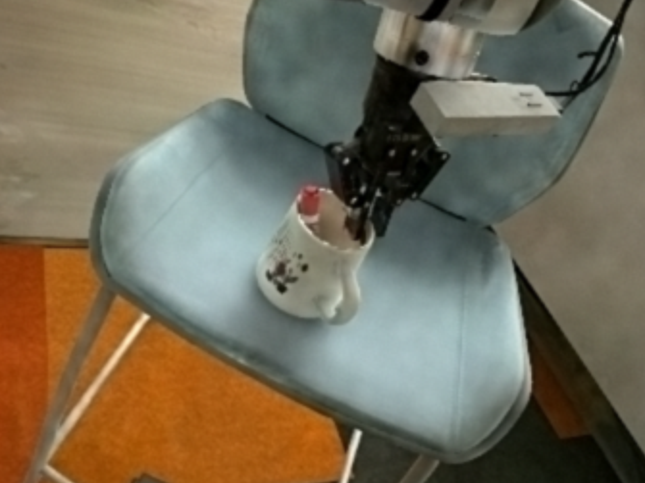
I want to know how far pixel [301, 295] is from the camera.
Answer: 0.626 m
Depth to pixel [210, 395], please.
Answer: 1.247 m
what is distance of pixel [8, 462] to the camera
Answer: 1.003 m
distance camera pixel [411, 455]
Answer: 1.344 m
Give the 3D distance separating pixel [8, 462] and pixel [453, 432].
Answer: 0.771 m
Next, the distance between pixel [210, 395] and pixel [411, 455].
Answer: 0.452 m
